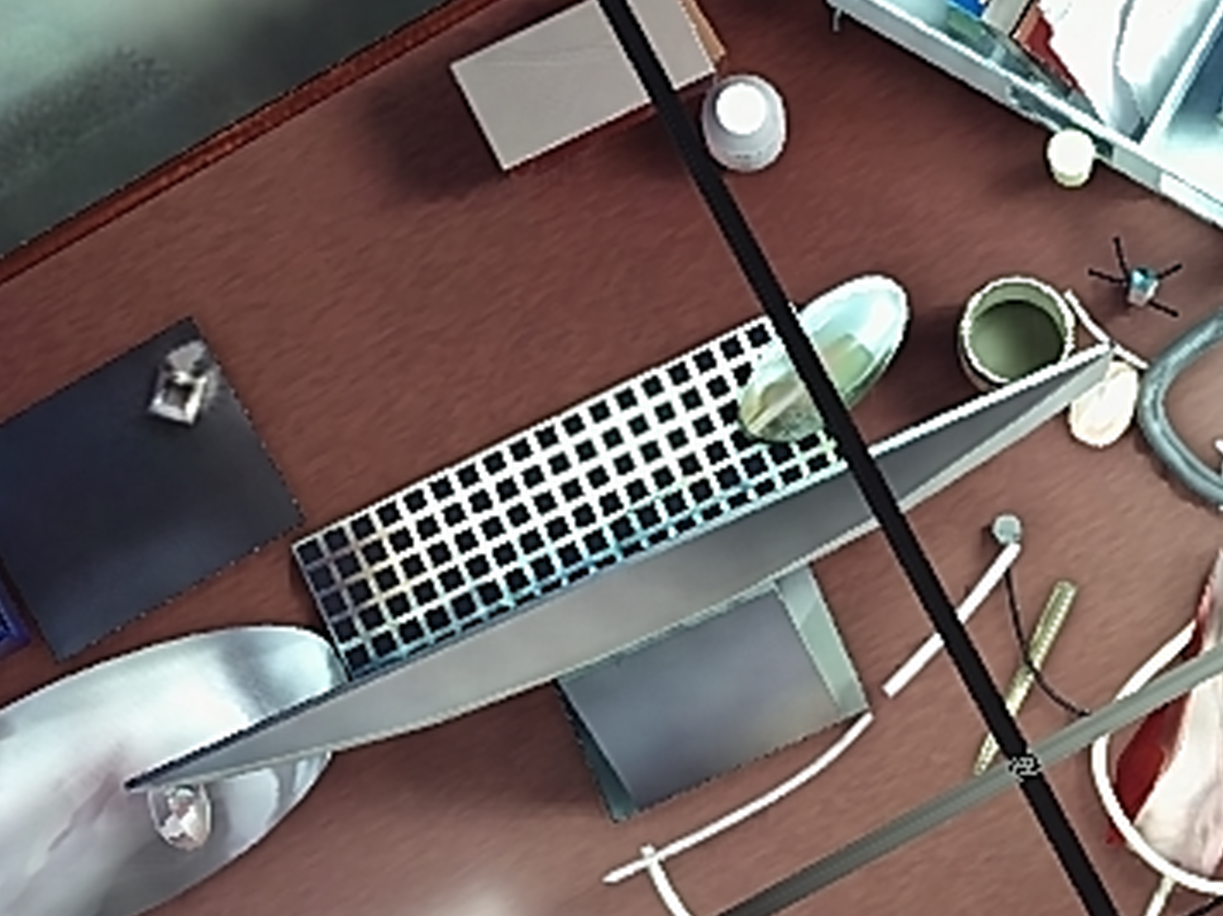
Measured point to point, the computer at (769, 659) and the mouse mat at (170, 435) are 0.5m apart.
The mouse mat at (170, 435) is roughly 0.2m across.
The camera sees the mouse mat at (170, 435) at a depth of 4.4m.
